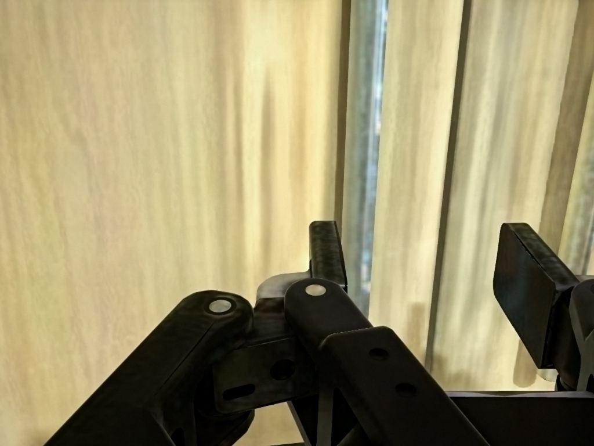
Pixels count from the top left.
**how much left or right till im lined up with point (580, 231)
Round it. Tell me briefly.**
Best guess: 8 cm to the right.

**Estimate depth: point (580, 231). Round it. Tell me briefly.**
Roughly 25 cm from the viewpoint.

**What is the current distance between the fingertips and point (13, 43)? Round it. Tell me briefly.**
15 cm away.

